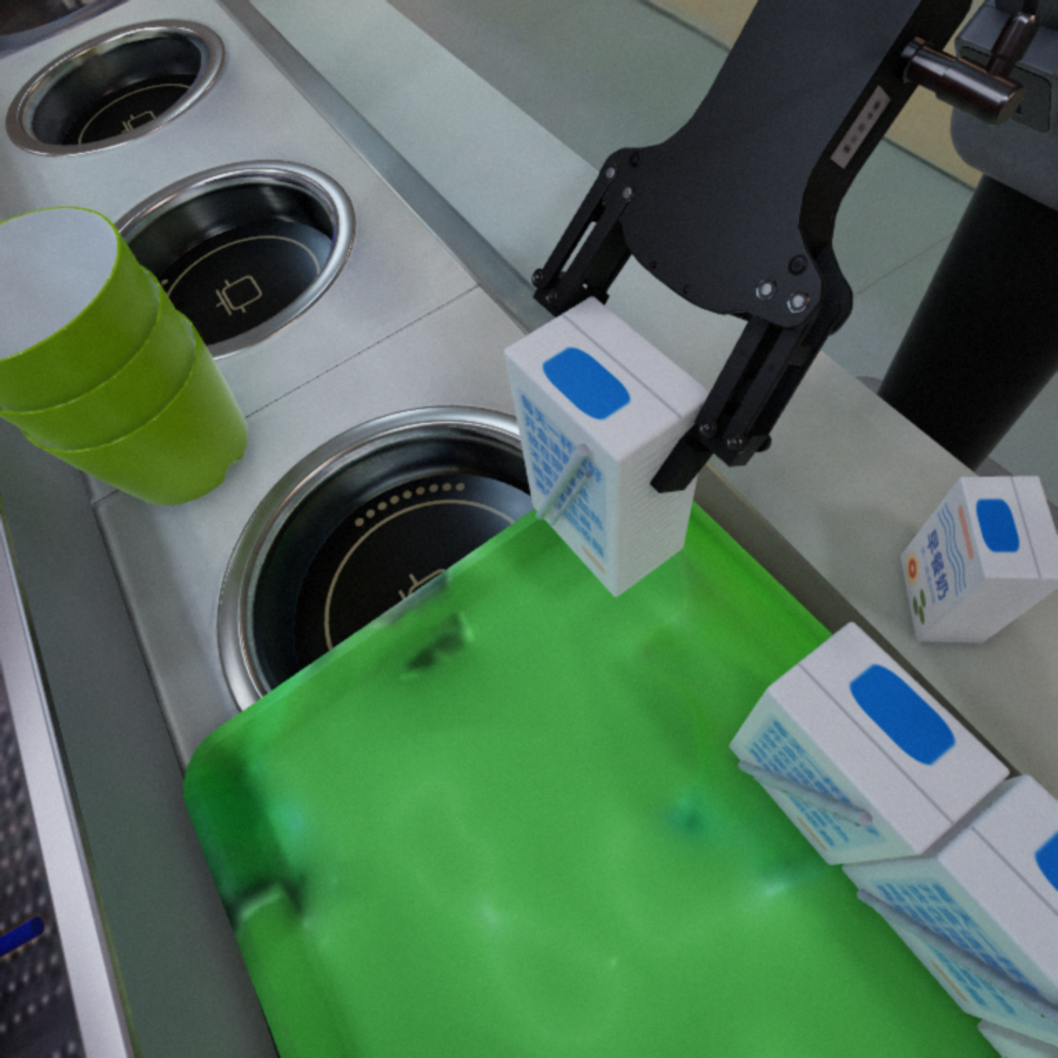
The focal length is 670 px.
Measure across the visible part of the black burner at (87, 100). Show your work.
Physical size ≈ 23.5 cm
Opposite edges: (8, 136), (221, 40)
Apparent size = √((221 - 8)² + (136 - 40)²) = 234 px
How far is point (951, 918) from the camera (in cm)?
21.3
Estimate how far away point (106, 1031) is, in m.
0.225
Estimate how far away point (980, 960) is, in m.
0.212
